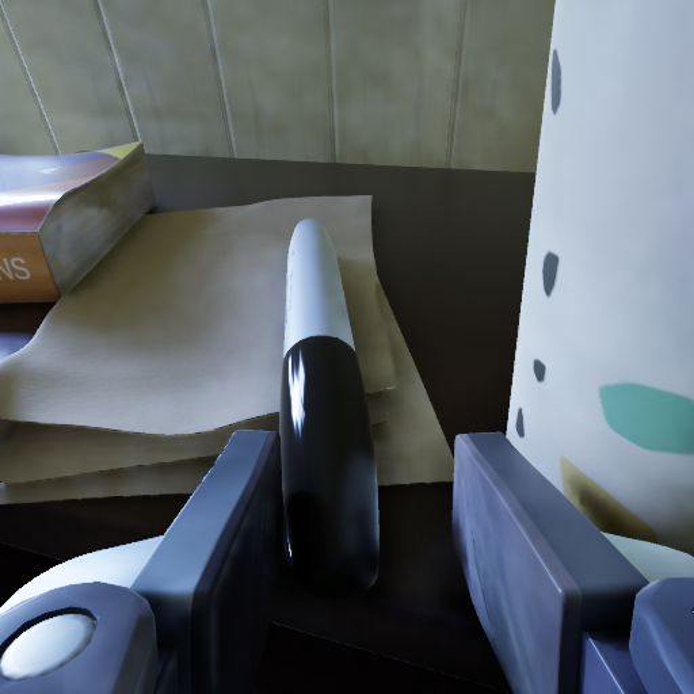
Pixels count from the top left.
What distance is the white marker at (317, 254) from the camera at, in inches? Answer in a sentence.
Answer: Relative to the camera, the white marker at (317, 254) sits at a depth of 5.4 inches.
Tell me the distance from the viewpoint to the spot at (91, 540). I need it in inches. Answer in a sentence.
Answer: By my estimate, the spot at (91, 540) is 3.5 inches from the camera.
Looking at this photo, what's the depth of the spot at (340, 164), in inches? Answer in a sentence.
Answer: From the viewpoint of this photo, the spot at (340, 164) is 11.6 inches away.
